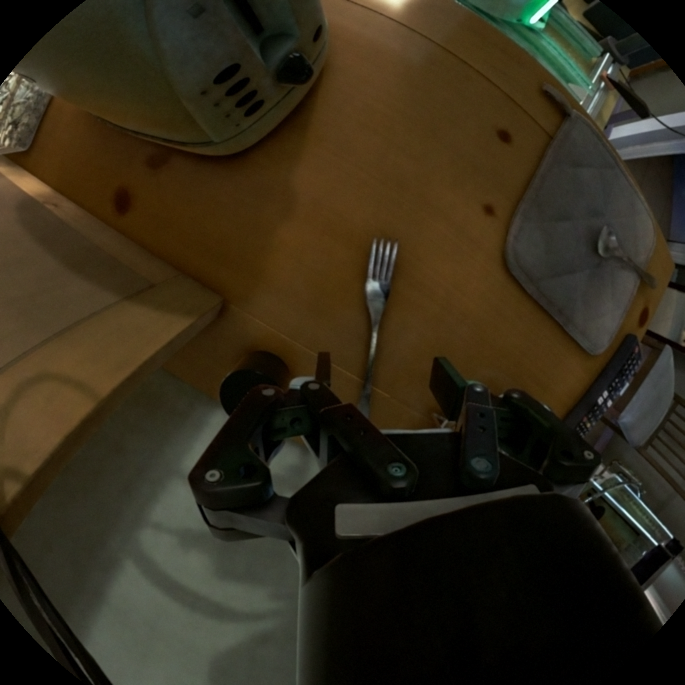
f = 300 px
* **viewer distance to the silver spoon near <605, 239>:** 20.9 cm
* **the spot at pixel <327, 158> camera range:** 20.3 cm
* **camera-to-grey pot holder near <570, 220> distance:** 20.9 cm
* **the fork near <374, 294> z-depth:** 24.1 cm
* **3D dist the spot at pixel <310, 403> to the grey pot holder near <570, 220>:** 29.1 cm
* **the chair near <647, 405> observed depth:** 80.3 cm
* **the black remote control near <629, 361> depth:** 24.5 cm
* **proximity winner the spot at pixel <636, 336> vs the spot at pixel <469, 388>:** the spot at pixel <469, 388>
